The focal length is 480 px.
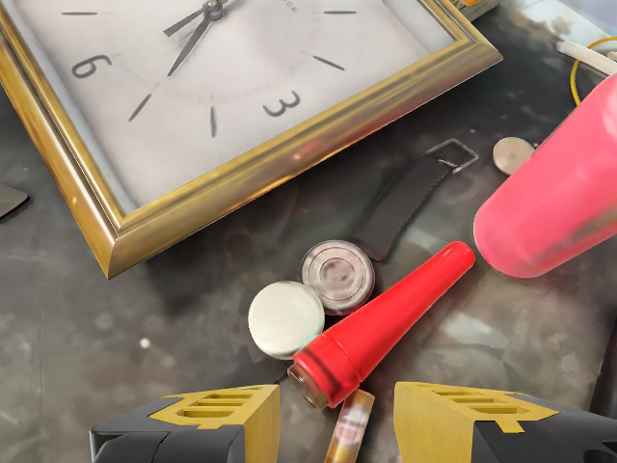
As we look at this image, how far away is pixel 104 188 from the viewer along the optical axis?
0.788ft

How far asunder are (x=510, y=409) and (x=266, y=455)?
0.181ft

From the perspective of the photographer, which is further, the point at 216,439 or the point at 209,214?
the point at 209,214

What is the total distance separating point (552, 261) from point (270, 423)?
19.1cm

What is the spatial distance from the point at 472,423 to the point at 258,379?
0.589ft

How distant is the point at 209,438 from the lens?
0.072 meters

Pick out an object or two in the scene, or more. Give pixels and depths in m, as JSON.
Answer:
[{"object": "wristwatch", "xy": [334, 269], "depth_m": 0.267}, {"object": "red tapered cylinder", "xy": [374, 330], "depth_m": 0.237}, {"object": "white round lid", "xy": [277, 317], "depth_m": 0.246}]

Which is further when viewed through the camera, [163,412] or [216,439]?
[163,412]

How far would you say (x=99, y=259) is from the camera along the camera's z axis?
0.233 meters

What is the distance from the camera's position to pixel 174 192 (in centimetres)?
24.2

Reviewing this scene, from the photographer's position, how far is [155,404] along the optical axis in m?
0.103

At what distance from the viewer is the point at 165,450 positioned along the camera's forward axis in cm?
6.7

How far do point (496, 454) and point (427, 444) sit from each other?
0.127 feet

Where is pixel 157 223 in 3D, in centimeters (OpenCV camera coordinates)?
(-7.4, -0.4, 23.5)

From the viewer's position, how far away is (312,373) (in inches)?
8.81

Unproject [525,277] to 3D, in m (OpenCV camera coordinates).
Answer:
(0.125, 0.026, 0.275)

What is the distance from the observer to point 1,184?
0.279m

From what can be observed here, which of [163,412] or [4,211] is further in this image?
[4,211]
